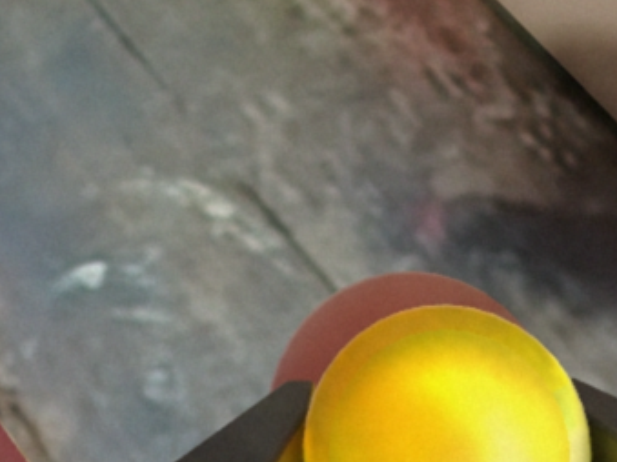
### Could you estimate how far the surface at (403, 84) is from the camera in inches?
11.1 inches

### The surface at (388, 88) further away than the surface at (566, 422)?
yes

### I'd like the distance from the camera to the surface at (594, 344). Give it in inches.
10.2 inches

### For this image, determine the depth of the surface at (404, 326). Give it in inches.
3.4 inches

